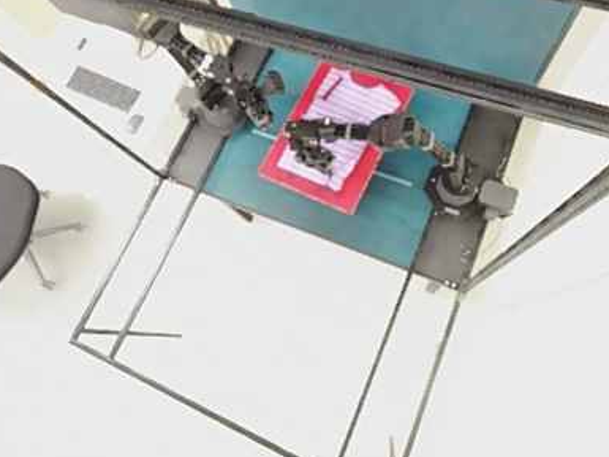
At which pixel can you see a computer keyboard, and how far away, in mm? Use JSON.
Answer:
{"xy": [114, 94], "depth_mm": 1778}

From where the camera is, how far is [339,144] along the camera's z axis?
140.2 cm

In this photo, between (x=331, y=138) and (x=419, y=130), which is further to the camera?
(x=331, y=138)

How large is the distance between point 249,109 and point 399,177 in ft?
1.856

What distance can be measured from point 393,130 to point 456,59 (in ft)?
1.761

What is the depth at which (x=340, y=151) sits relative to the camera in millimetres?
1394

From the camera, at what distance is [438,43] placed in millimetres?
1323

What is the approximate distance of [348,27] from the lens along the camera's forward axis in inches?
56.80

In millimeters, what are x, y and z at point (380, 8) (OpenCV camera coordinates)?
(256, -727, 1299)

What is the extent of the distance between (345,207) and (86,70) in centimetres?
136.4

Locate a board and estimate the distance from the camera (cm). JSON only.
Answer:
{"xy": [358, 182], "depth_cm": 135.3}

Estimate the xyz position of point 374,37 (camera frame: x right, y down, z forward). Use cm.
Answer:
(25.9, -69.7, 143.2)

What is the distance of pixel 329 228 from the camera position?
4.644ft

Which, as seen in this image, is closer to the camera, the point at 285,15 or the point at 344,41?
the point at 344,41

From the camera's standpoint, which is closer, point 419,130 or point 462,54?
point 419,130

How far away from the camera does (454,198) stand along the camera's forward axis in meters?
1.261

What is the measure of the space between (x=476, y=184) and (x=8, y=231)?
211.6cm

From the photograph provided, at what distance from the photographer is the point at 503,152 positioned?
4.470ft

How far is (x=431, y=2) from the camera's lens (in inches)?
46.77
